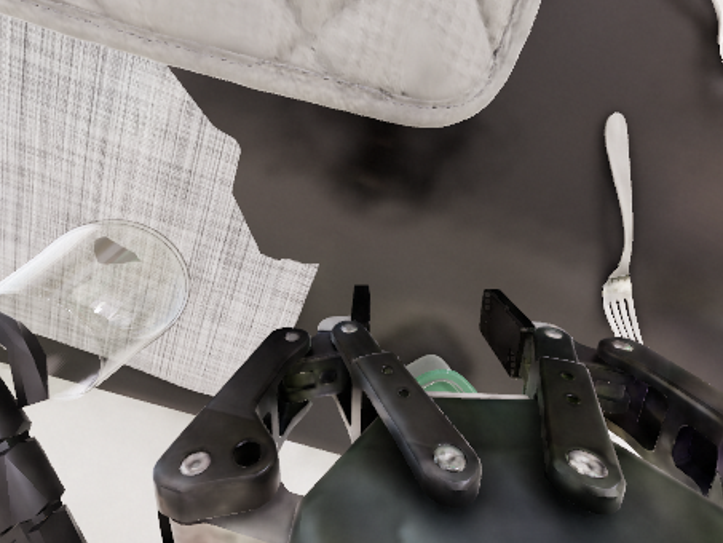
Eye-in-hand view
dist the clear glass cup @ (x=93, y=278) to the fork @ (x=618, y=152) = 33.3 cm
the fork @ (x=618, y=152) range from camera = 23.8 cm
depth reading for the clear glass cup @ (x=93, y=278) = 18.6 cm
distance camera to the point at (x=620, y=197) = 24.5 cm
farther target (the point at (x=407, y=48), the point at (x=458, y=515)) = The point at (x=407, y=48)
